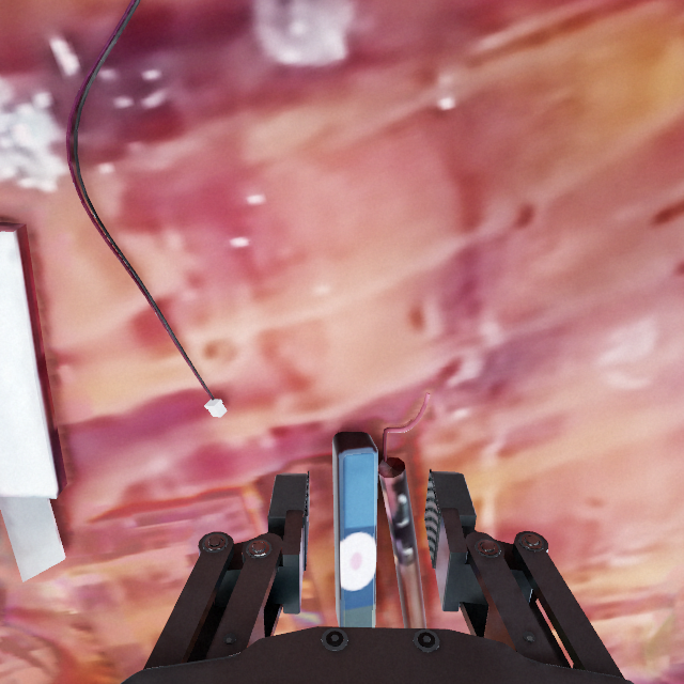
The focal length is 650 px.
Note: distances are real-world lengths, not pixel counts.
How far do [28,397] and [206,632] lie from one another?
89mm

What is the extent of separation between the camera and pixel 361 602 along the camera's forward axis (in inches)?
8.48

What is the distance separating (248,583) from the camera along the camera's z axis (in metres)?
0.134

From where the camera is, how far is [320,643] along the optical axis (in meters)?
0.117

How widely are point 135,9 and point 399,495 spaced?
0.478 feet

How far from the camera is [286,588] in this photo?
0.145 metres

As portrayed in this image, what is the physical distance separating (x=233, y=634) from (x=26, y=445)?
0.104 metres

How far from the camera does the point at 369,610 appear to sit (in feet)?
0.715

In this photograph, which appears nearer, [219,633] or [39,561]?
[219,633]

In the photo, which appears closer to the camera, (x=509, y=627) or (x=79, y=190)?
(x=509, y=627)

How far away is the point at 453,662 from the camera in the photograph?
114 mm

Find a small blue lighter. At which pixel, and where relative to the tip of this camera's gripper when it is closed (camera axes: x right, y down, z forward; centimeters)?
[355, 527], offset (-0.3, 1.7, 2.8)

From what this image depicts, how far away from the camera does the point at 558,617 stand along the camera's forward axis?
0.415 feet

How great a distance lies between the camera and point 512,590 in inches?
5.20

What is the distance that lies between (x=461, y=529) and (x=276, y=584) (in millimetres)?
43

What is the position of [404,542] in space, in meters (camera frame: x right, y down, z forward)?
(0.020, 0.063, 0.206)

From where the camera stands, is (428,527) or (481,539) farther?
(428,527)

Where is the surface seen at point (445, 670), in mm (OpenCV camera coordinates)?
(18, 56, 112)
